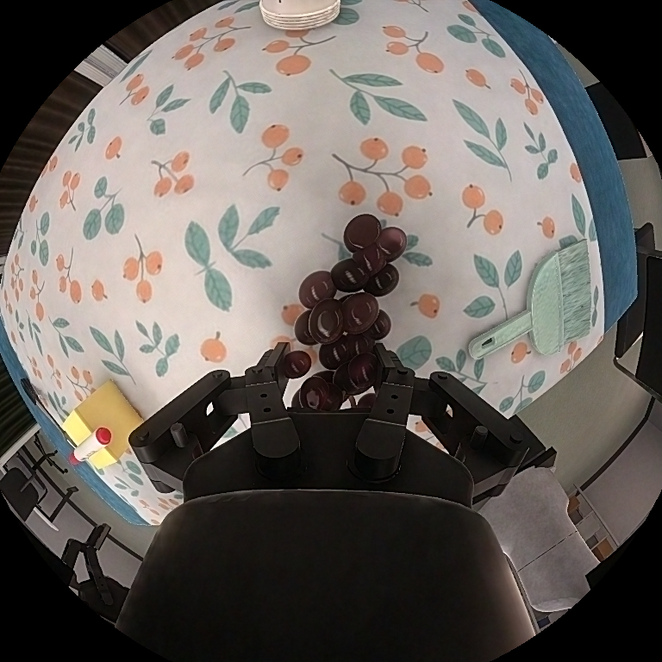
From where the picture was taken, the green brush at (561, 305) is about 183 millimeters away.
Looking through the camera, the spot at (473, 246) is about 178 millimeters away.
The red capped marker at (97, 444) has a depth from the camera of 139 millimeters.
The estimated distance from the spot at (424, 514) to the green brush at (561, 305) is 280 millimeters.
